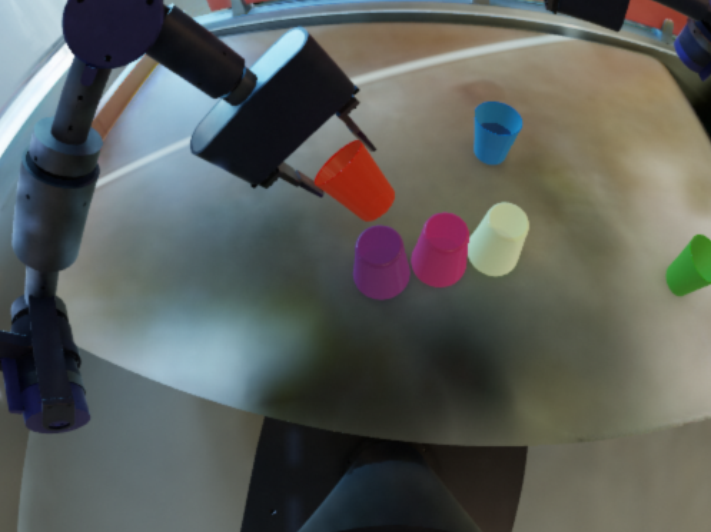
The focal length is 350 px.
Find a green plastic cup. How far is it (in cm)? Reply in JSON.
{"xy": [684, 272], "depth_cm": 31.1}
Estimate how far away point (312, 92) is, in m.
0.312
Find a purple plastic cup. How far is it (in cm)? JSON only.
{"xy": [372, 248], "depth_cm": 40.6}
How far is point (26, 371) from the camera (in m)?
0.231
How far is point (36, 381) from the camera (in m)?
0.228
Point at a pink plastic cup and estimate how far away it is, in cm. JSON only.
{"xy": [452, 235], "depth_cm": 39.4}
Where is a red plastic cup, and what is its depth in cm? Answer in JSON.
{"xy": [369, 183], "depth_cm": 41.2}
